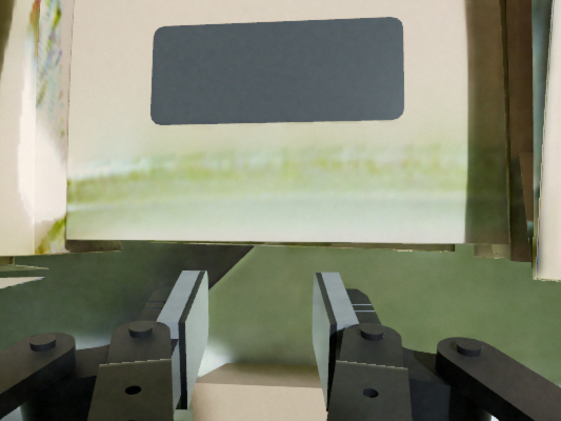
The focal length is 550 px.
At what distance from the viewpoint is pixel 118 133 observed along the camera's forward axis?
17.2 cm

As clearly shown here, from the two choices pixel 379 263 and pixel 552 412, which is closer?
pixel 552 412

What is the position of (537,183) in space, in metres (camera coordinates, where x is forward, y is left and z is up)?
(0.135, -0.062, 0.007)

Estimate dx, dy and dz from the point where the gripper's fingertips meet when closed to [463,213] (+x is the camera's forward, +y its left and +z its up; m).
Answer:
(0.001, -0.057, 0.028)

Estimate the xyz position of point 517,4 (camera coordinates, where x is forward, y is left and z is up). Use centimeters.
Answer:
(16.3, -7.0, 6.1)

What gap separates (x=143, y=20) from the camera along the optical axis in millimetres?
174

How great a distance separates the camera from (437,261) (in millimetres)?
397

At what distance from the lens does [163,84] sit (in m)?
0.170

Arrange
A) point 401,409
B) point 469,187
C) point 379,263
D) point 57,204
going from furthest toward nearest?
1. point 379,263
2. point 57,204
3. point 469,187
4. point 401,409

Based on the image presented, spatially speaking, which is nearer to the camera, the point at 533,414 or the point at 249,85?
the point at 533,414

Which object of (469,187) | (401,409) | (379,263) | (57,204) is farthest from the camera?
(379,263)

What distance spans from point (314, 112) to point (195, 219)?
0.159 feet

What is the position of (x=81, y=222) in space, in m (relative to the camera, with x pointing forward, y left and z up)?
(0.173, 0.063, -0.004)

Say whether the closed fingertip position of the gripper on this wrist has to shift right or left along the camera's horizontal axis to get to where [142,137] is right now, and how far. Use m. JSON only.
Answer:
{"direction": "left", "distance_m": 0.037}

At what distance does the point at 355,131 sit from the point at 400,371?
0.086m

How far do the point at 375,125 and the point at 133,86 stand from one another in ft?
0.251

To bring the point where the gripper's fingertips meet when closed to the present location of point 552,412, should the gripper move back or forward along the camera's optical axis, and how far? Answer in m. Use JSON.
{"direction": "back", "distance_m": 0.064}

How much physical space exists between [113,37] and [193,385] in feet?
0.364

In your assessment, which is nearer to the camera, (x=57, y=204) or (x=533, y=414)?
(x=533, y=414)

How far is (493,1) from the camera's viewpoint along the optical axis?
0.163 metres

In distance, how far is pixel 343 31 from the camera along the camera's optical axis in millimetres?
166

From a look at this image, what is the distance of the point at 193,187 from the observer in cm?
16.8

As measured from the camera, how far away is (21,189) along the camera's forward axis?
16.9 cm

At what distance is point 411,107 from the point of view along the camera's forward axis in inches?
6.32

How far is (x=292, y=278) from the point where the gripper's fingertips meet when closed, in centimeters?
25.8

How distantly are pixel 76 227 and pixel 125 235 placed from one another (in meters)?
0.017

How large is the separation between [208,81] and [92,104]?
39 mm
